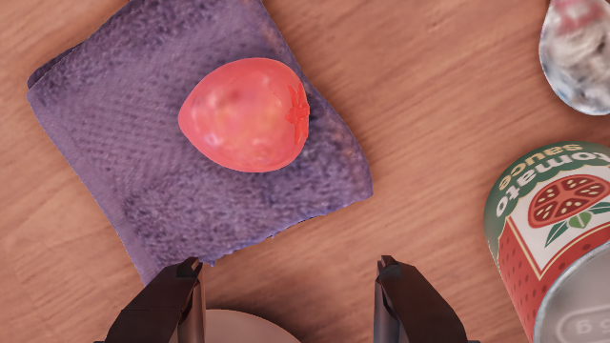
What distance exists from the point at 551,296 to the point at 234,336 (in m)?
0.124

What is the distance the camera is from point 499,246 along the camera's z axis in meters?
0.220

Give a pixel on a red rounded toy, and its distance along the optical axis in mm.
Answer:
(232, 102), 191 mm

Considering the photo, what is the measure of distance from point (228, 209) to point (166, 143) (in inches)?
1.38

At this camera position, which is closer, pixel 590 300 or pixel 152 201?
pixel 590 300

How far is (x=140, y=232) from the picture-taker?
247 mm

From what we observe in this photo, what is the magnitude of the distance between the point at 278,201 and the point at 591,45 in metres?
0.130

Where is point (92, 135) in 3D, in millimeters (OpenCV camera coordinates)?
(-82, -14, 234)

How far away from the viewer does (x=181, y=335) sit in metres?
0.146

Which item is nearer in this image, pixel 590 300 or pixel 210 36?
pixel 590 300

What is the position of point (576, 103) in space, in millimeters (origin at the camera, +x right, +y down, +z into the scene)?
(100, -25, 223)

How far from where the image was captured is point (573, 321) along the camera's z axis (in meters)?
0.181

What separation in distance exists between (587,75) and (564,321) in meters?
0.095

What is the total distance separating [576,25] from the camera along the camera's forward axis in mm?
221

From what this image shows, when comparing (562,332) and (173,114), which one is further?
(173,114)

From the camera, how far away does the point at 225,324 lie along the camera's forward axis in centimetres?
25.1

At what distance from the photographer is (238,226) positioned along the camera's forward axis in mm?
243

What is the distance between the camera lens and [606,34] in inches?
8.70
